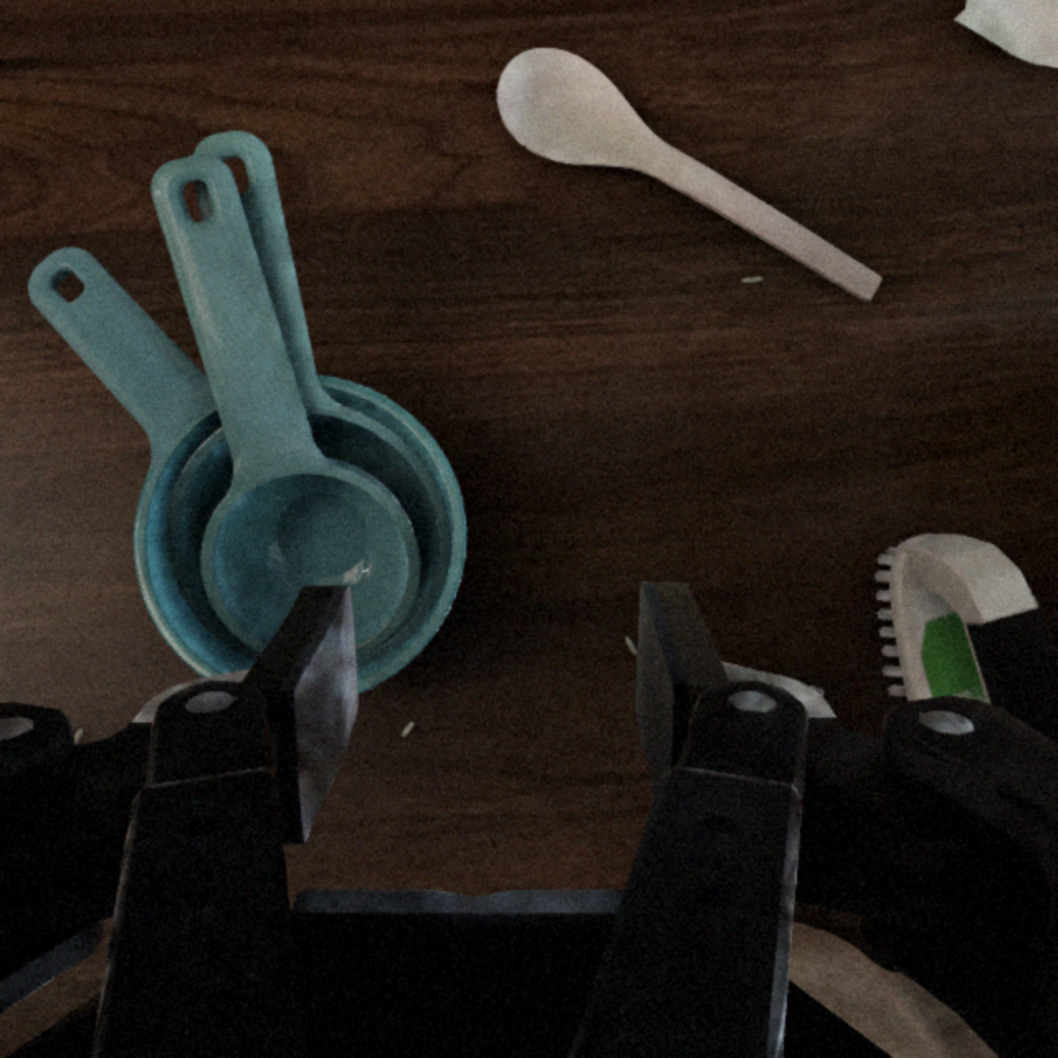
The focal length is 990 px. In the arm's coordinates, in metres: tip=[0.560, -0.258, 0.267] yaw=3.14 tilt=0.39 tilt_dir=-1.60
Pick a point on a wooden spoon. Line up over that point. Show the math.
Wooden spoon: at (576, 103)
Spot straight below the gripper: (508, 626)
Error right in the picture ≈ 0.024 m
Error up in the picture ≈ 0.181 m
Picture right, in the arm's axes = (cos(yaw), sin(yaw)) = (cos(3.14), sin(3.14)) = (-1.000, 0.002)
Picture up, in the arm's axes = (-sin(yaw), cos(yaw)) = (-0.002, -1.000)
Move = error right × picture right + error up × picture up = 0.024 × (-1.000, 0.002) + 0.181 × (-0.002, -1.000) = (-0.024, -0.181) m
New position = tip + move = (0.560, -0.258) + (-0.024, -0.181) = (0.536, -0.439) m
Length of the move = √((-0.024)² + (-0.181)²) = 0.183 m
Lined up before the move (within 0.02 m)? 0.183 ≥ 0.02, so no
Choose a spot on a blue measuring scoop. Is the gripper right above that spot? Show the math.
Blue measuring scoop: at (276, 516)
Spot straight below the gripper: (508, 626)
Error right in the picture ≈ -0.073 m
Error up in the picture ≈ 0.035 m
Picture right, in the arm's axes = (cos(yaw), sin(yaw)) = (cos(3.14), sin(3.14)) = (-1.000, 0.002)
Picture up, in the arm's axes = (-sin(yaw), cos(yaw)) = (-0.002, -1.000)
Move = error right × picture right + error up × picture up = -0.073 × (-1.000, 0.002) + 0.035 × (-0.002, -1.000) = (0.073, -0.035) m
New position = tip + move = (0.560, -0.258) + (0.073, -0.035) = (0.633, -0.293) m
Length of the move = √(0.073² + (-0.035)²) = 0.081 m
Lined up (within 0.02 m)? 0.081 ≥ 0.02, so no
